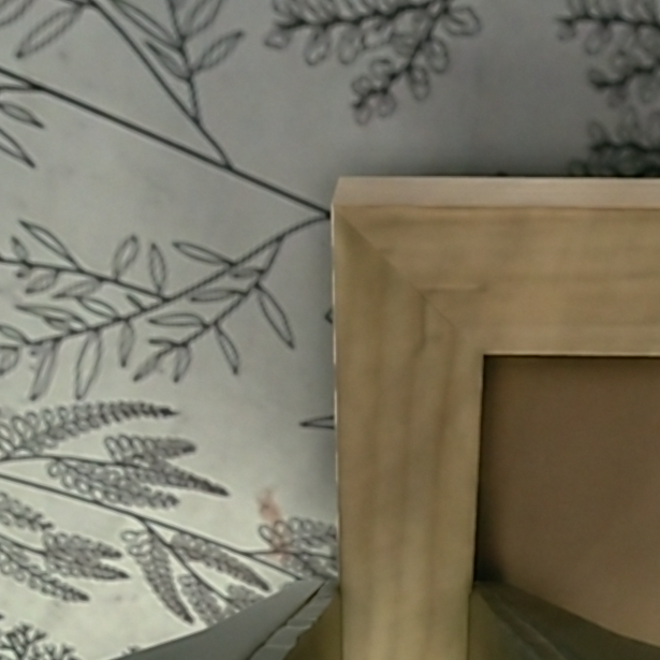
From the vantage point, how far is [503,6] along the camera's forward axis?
0.343 ft

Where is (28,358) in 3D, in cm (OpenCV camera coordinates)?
(-4.1, 0.4, 12.6)

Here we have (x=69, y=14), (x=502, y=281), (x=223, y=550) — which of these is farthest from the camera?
(x=223, y=550)

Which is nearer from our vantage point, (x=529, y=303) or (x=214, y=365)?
(x=529, y=303)

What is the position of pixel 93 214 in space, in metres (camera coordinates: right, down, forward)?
(-0.030, -0.015, 0.118)

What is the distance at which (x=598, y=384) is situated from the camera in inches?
3.77

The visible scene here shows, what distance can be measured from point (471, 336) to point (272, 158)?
0.04 m

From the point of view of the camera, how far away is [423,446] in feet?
0.31

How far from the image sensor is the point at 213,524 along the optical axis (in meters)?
0.13

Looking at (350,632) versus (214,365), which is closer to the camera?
(350,632)

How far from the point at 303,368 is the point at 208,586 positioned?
0.04 meters

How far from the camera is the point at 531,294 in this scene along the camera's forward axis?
0.286 ft

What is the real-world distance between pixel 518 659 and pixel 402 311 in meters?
0.04

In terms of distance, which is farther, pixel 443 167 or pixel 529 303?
pixel 443 167

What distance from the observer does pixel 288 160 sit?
4.45 inches

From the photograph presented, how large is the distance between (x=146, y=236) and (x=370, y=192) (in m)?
0.04

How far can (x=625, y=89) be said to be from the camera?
106 mm

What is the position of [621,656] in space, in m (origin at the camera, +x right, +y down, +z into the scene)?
(0.019, 0.022, 0.057)

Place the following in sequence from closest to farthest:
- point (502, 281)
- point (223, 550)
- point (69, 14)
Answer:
point (502, 281)
point (69, 14)
point (223, 550)

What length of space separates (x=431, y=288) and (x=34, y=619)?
0.298 feet

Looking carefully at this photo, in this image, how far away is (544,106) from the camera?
107 millimetres

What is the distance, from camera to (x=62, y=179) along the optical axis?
0.385 ft
